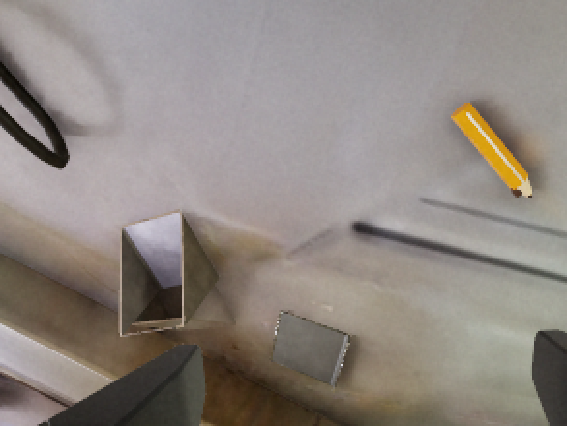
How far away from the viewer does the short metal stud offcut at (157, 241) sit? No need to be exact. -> Approx. 35 centimeters.
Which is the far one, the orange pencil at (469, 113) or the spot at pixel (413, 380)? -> The spot at pixel (413, 380).
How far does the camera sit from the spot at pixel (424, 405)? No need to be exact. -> Approx. 35 centimeters.
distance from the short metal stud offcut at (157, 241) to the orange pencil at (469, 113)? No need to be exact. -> Approx. 19 centimeters.
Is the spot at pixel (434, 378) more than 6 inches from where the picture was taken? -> Yes.
